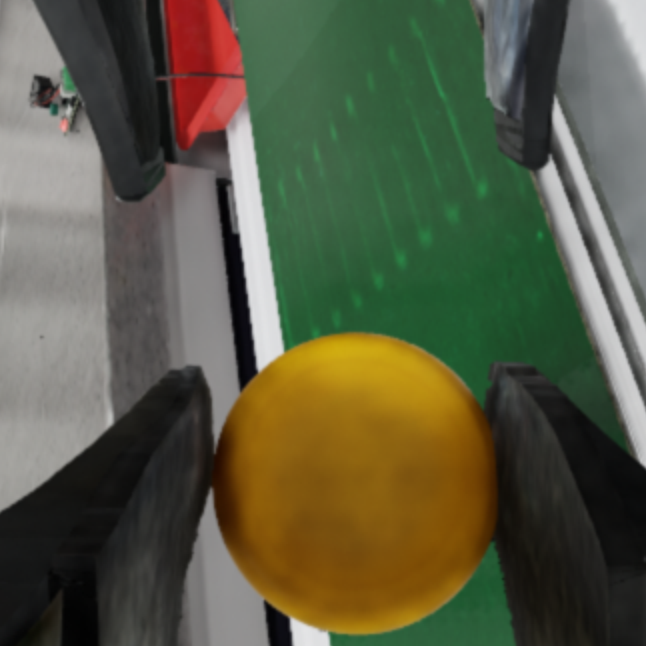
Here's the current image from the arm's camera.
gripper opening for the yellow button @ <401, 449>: 0.036 meters.
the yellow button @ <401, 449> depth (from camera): 0.102 meters.
